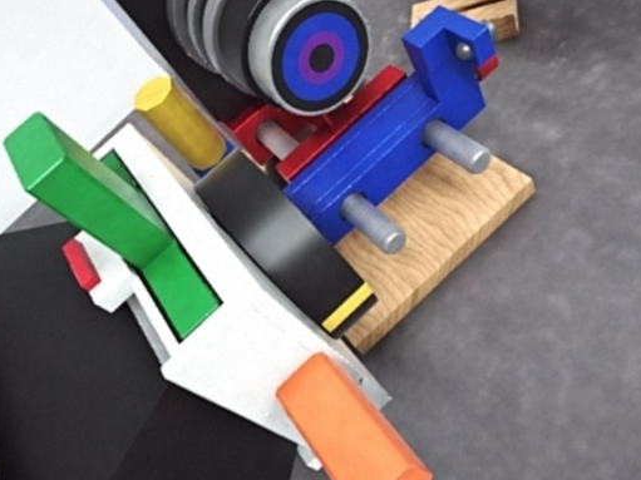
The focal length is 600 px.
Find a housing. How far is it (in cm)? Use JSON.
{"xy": [305, 385], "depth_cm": 14.4}
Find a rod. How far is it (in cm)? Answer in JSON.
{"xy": [349, 209], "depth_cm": 25.2}
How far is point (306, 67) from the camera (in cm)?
22.1
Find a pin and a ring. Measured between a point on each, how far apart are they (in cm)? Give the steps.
Pin: at (166, 99), depth ~ 18.6 cm
Ring: at (314, 280), depth ~ 15.3 cm
Difference in the image plane ~ 7.0 cm
Depth difference = 18.6 - 15.3 = 3.3 cm
Total distance = sqrt(difference in the image plane**2 + depth difference**2) = sqrt(7.0**2 + 3.3**2) = 7.7 cm
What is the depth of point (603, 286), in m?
0.294
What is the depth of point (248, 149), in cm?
31.0
